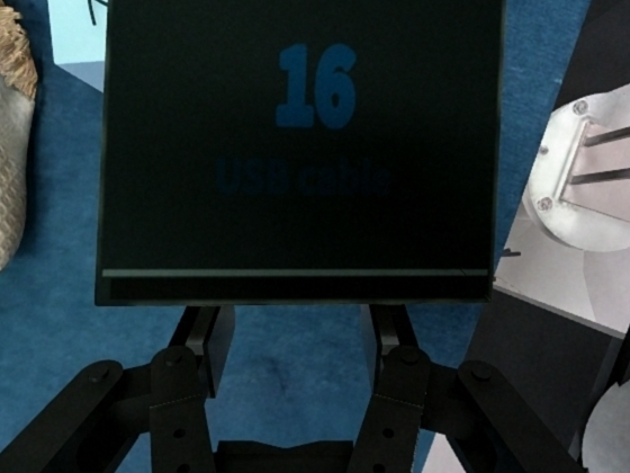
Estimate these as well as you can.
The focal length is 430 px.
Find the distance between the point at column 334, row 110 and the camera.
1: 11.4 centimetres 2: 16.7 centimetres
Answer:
1
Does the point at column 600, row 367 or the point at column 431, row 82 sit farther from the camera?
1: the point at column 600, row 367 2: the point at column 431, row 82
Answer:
1
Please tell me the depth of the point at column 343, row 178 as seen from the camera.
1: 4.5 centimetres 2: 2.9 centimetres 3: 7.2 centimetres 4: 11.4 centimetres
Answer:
4
